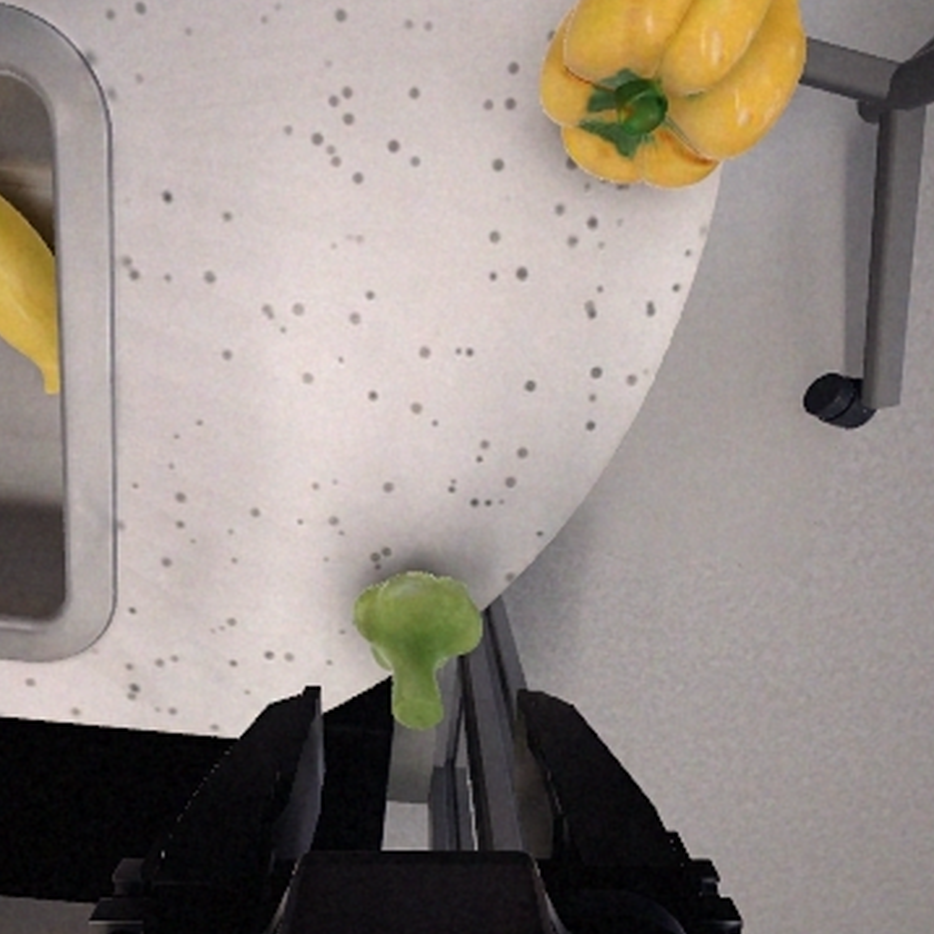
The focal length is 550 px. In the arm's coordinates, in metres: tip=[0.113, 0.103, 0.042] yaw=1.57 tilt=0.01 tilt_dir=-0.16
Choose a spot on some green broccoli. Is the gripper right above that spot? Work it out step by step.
Green broccoli: pixel (431, 611)
Where the gripper would land: (419, 708)
Offset right in the picture ≈ 0.003 m
Offset up in the picture ≈ 0.015 m
Picture right, in the arm's axes = (cos(yaw), sin(yaw)) = (cos(1.57), sin(1.57)) = (0.001, 1.000)
Picture up, in the arm's axes = (-sin(yaw), cos(yaw)) = (-1.000, 0.001)
Move = offset right * picture right + offset up * picture up = 0.003 * (0.001, 1.000) + 0.015 * (-1.000, 0.001) = (-0.015, 0.003) m
New position = tip + move = (0.113, 0.103) + (-0.015, 0.003) = (0.098, 0.106) m
Distance to move = sqrt((-0.015)^2 + 0.003^2) = 0.015 m
Lined up (within 0.02 m)? 0.015 < 0.02, so yes
